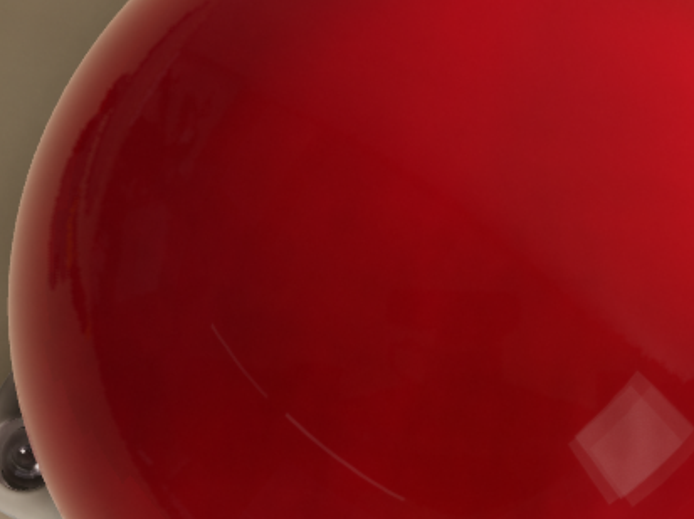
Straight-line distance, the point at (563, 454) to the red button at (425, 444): 11 millimetres.
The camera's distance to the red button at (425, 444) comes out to 137 millimetres.
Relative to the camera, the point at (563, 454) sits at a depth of 137 millimetres.
